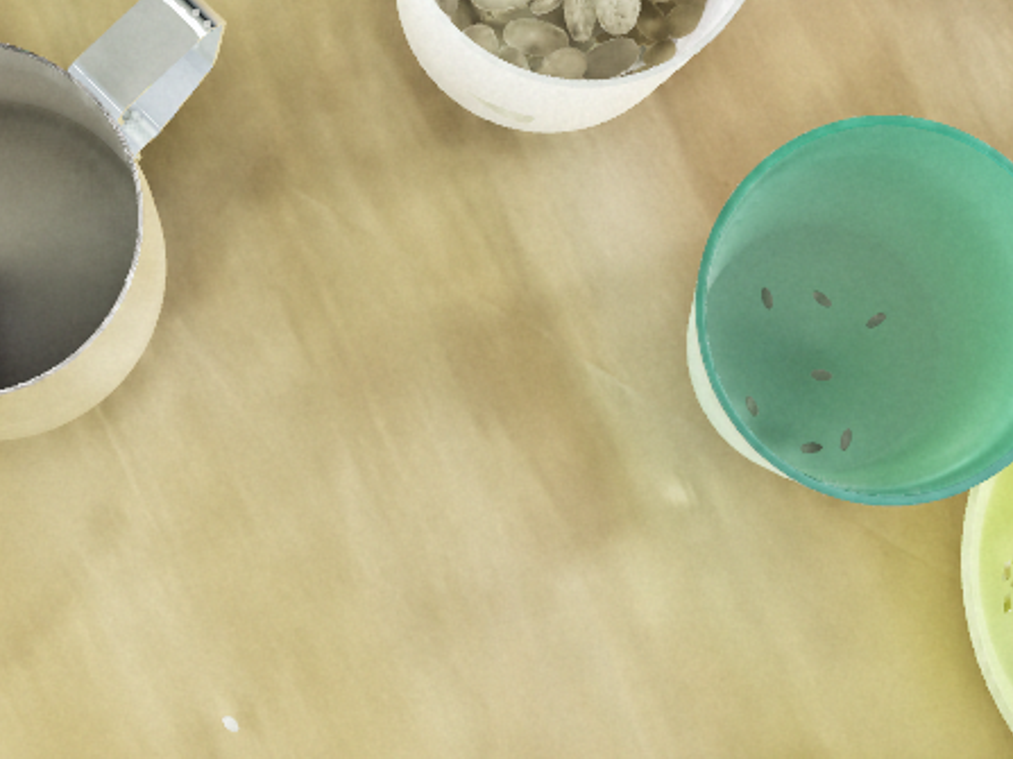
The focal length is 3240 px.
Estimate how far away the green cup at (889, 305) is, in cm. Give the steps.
Physical size ≈ 7.6 cm
Edges: (827, 494), (949, 127)
Apparent size = √((949 - 827)² + (494 - 127)²) = 387 px
Distance from the camera = focal length · physical size / apparent size = 3240 · 7.6 / 387 = 63.6 cm
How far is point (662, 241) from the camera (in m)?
0.70
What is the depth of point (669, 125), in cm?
70.8
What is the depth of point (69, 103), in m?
0.66
